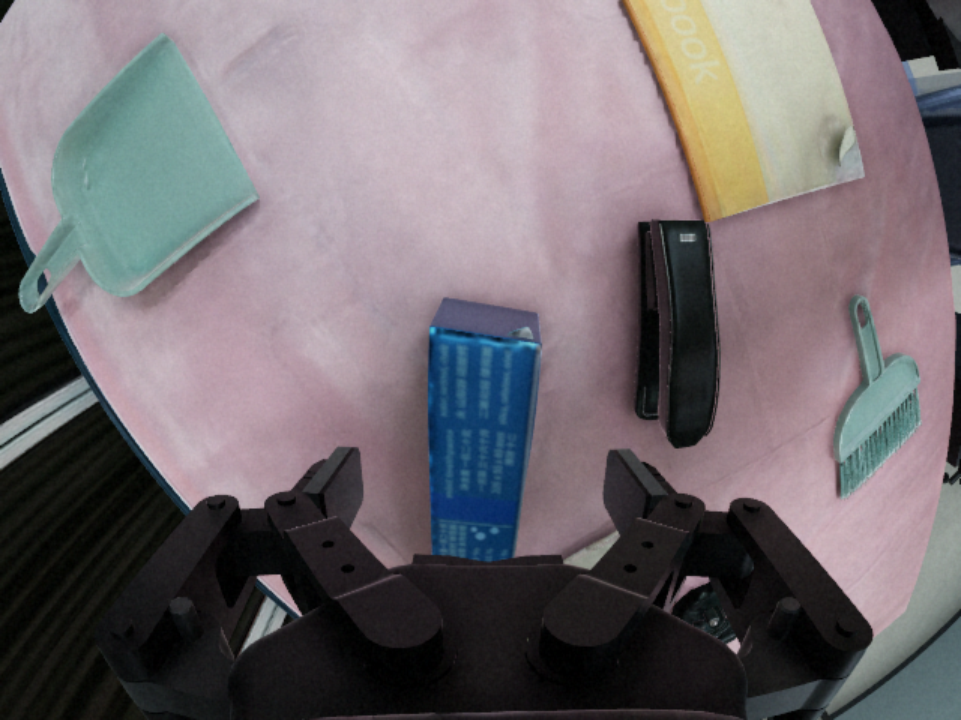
You point straight at the black stapler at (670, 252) after moving 9.2 cm right and 8.1 cm up.
The distance separating the thin booklet from the fingertips is 27.1 cm.
Before approaching the blue box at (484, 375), the arm must first move 0.1 cm right and 2.1 cm up.
The green small brush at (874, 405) sits 35.4 cm from the gripper's fingertips.
